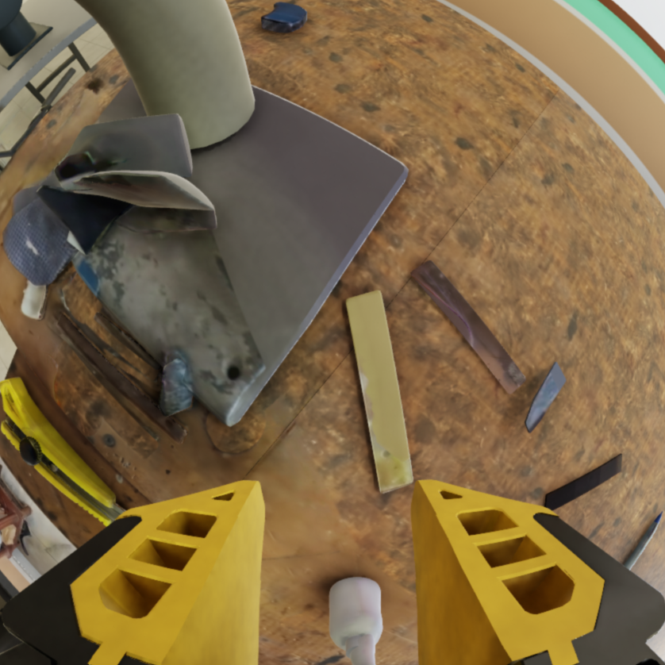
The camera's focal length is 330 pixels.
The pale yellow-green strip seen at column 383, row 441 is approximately 2cm in width.
